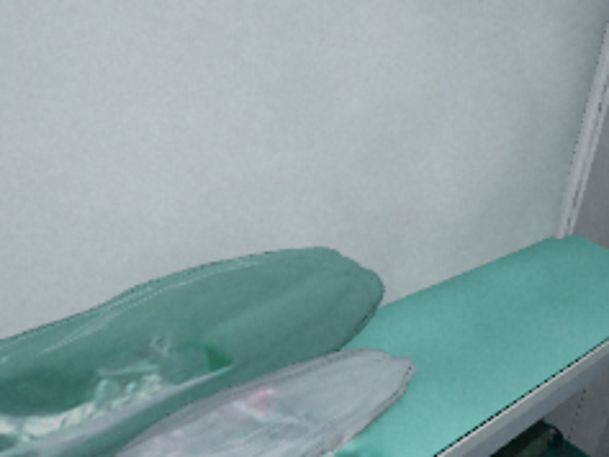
Work out how much farther the point at <602, 419> lies from the camera than the point at <355, 440> does. Tell me briefly.
1096 millimetres farther.
Quick one: depth of the point at <533, 329>? Tell me briefly.
Somewhere near 710 millimetres.
What depth does the camera see the point at <571, 370> at? Tell me briefly.
About 645 millimetres.
Any idea how far the point at <512, 412> is from the point at <571, 370>? Tell me briefly.
roughly 110 millimetres
Estimate depth: the point at <484, 442>. Tell me briefly.
582 millimetres.
What's the 3D distance the point at <355, 440> to the point at <602, 419>? Tell me briefly.
Estimated: 1430 millimetres.
